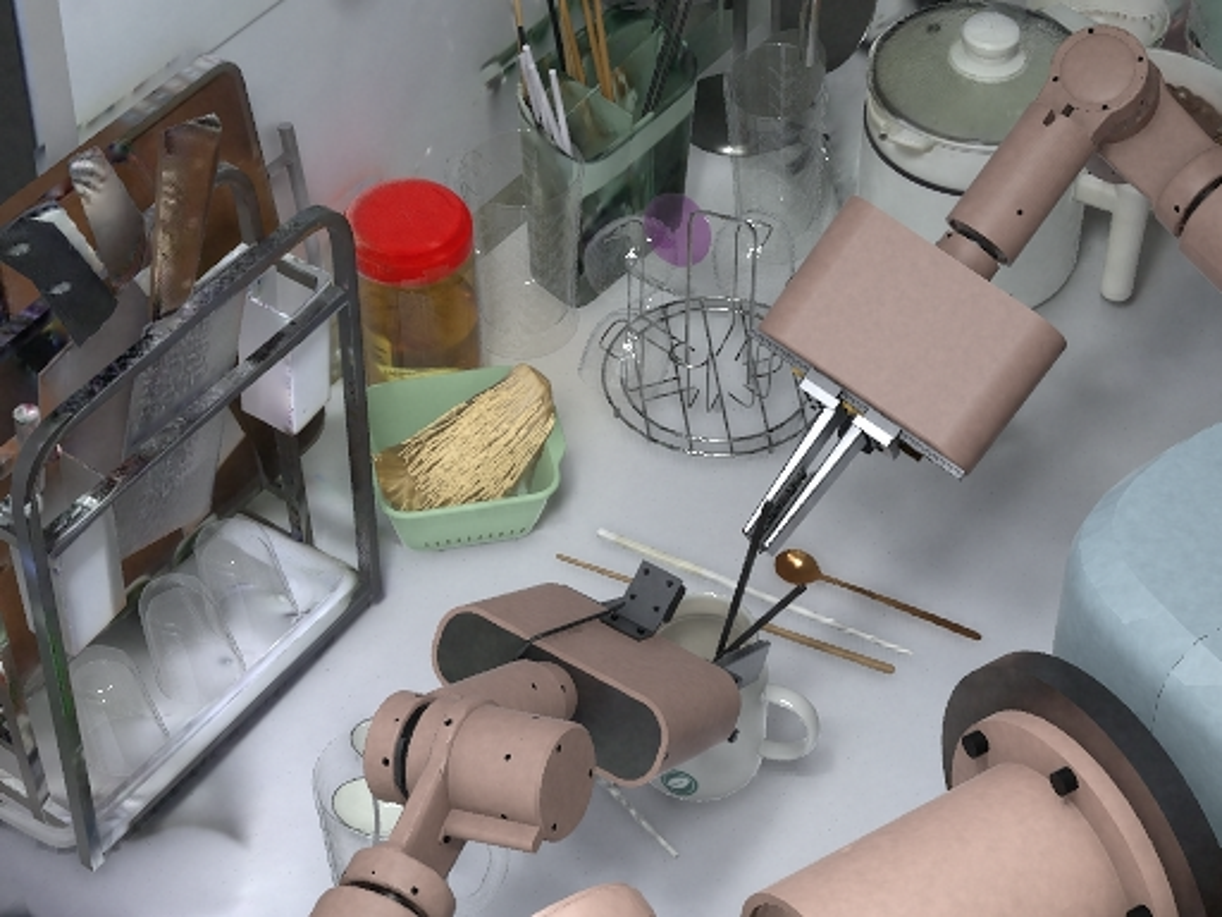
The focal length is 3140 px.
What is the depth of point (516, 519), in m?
2.049
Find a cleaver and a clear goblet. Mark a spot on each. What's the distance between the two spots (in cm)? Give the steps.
Cleaver: at (175, 235), depth ≈ 167.5 cm
Clear goblet: at (626, 361), depth ≈ 210.2 cm
Gap across the image ≈ 24.9 cm
Depth gap = 210.2 − 167.5 = 42.7 cm
Distance = √(gap across the image² + depth gap²) = √(24.9² + 42.7²) = 49.4 cm
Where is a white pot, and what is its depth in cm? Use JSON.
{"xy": [948, 165], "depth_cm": 212.7}
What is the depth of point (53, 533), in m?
1.693
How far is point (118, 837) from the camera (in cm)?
188.5
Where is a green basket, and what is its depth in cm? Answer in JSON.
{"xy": [504, 526], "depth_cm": 205.5}
